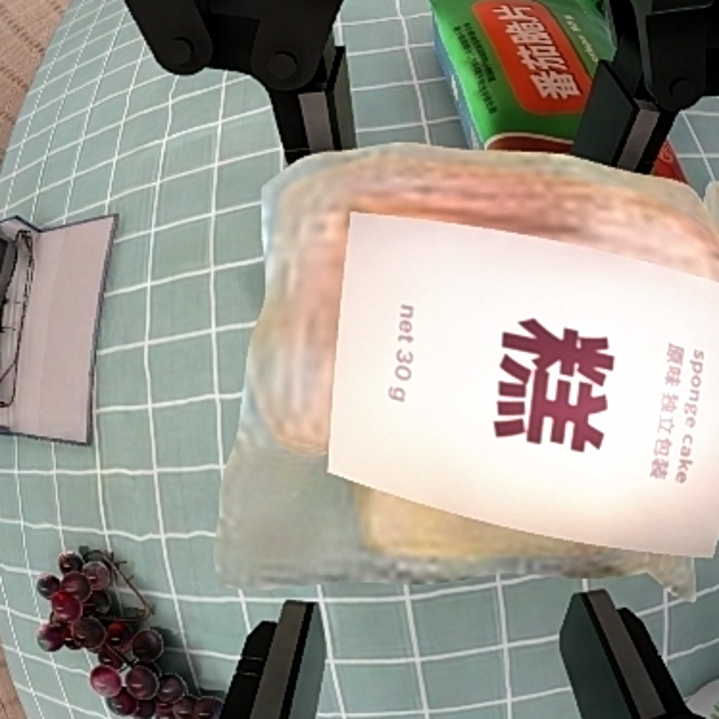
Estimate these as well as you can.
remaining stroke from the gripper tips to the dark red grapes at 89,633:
2 inches
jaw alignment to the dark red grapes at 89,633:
left: 8 inches, then down: 5 inches
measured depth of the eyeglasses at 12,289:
9 inches
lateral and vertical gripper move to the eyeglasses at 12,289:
left: 12 inches, then up: 2 inches
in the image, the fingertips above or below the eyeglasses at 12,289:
below
